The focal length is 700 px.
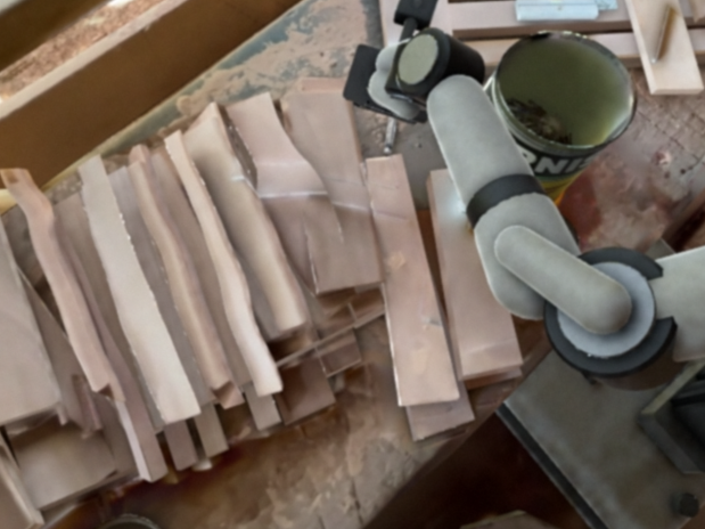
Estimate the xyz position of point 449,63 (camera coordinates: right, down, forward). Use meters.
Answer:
(0.083, -0.173, 0.595)

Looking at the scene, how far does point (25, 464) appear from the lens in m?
0.786

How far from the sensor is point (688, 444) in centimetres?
121.3

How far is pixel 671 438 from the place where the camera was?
1226mm

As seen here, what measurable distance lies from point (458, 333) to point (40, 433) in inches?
18.92

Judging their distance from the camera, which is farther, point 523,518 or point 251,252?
point 523,518

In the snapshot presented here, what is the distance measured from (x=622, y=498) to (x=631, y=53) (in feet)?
2.565

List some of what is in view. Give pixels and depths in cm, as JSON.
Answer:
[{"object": "wooden slat", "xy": [256, 125], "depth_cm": 88.8}]

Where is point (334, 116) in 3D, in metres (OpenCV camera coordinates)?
(-0.024, -0.195, 0.916)

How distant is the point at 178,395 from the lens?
2.481ft

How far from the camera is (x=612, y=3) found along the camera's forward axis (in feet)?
3.218

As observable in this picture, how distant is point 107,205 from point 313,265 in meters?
0.247

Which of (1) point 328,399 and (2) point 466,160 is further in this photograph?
(1) point 328,399

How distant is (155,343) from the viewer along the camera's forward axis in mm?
773

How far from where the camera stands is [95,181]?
2.701 feet

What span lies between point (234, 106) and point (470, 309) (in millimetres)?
399

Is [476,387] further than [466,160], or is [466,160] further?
[476,387]

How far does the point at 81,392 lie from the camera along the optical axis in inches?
31.76
